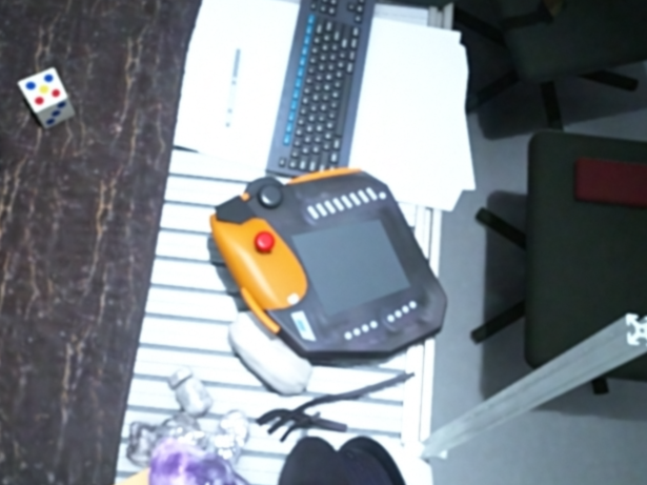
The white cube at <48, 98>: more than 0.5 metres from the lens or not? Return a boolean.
True
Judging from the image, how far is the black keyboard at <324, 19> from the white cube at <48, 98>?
Roughly 0.45 metres.
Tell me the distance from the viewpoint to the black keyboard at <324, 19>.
The black keyboard at <324, 19> sits about 1.26 metres away.
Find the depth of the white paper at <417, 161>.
Depth: 1.21 metres.
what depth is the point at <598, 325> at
The depth is 1.47 metres.
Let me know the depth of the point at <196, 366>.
1.09 metres or so.
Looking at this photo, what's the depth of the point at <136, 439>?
About 1.03 metres.
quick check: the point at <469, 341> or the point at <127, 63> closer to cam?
The point at <127, 63> is closest.
